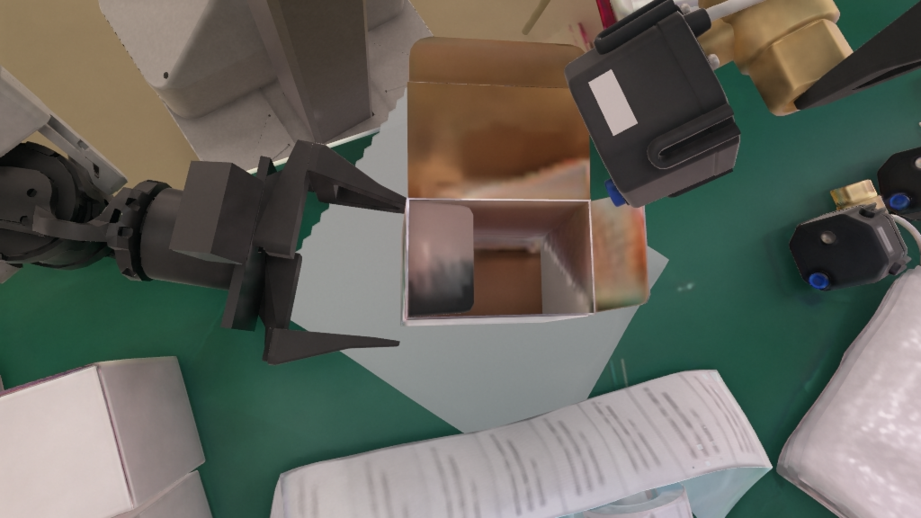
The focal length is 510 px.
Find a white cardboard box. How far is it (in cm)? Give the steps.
Pixel: (536, 232)
Edges: (525, 41), (525, 322)
Size in the image = 322 - 41 = 281 px
True size ≈ 20.0 cm
Distance from the camera = focal length × true size / size in the image = 510 × 20.0 / 281 = 36.3 cm
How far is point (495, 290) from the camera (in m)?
0.393
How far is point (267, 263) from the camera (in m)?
0.337
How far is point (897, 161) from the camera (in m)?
0.438
